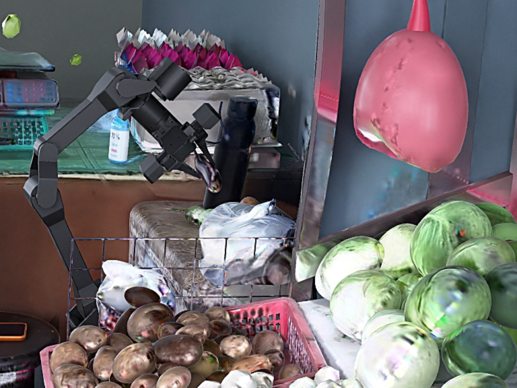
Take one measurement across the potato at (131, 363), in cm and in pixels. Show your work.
Physical size ≈ 7.3 cm
Edges: (113, 373), (154, 352)
Apparent size = sqrt((154 - 113)^2 + (373 - 352)^2) = 46 px
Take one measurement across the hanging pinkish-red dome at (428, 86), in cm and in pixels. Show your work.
Physical size ≈ 18.5 cm
Edges: (366, 62), (468, 102)
Apparent size = sqrt((468 - 366)^2 + (102 - 62)^2) = 110 px
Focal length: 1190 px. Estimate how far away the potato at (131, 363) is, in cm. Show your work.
Distance = focal length * physical size / apparent size = 1190 * 7.3 / 46 = 188.8 cm
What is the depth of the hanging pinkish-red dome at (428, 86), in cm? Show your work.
Distance = focal length * physical size / apparent size = 1190 * 18.5 / 110 = 200.1 cm
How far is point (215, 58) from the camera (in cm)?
305.5
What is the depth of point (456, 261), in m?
1.861
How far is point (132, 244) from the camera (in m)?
2.643
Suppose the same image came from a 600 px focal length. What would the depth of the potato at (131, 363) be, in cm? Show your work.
Distance = focal length * physical size / apparent size = 600 * 7.3 / 46 = 95.2 cm
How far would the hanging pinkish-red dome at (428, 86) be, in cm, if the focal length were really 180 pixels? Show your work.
Distance = focal length * physical size / apparent size = 180 * 18.5 / 110 = 30.3 cm
